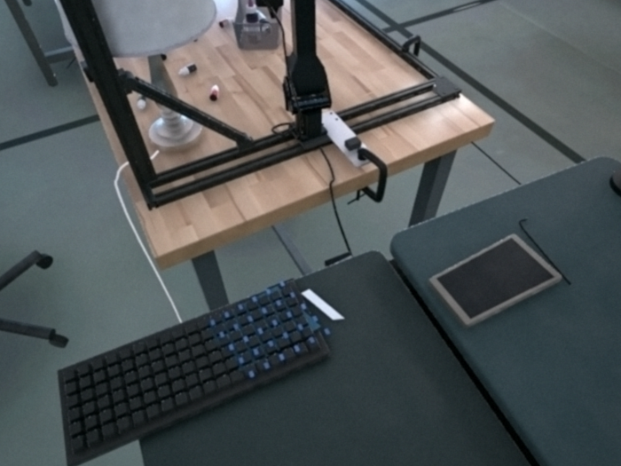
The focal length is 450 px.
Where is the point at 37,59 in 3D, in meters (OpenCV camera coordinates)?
(-1.415, -0.897, 2.305)

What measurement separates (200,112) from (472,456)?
2.309 feet

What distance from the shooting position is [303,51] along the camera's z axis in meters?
0.84

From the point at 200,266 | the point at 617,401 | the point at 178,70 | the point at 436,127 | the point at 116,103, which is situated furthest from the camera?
the point at 178,70

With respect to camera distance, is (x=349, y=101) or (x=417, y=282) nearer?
(x=417, y=282)

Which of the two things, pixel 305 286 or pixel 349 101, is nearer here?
pixel 305 286

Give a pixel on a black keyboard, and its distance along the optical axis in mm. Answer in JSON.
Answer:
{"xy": [155, 383], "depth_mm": 605}

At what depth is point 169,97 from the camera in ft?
2.55

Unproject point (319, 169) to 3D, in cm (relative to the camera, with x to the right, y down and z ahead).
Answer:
(1.9, -13.3, 93.3)

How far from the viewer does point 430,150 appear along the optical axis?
3.234 ft

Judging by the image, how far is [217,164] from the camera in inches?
36.81

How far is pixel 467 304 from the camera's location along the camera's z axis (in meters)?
0.64

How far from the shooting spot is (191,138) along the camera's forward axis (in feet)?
3.17

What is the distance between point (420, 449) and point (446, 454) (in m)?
0.03

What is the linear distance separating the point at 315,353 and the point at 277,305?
9.2 centimetres

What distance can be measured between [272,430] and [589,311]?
473mm

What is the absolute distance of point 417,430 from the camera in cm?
57.9

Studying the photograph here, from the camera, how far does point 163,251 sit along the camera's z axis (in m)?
0.80
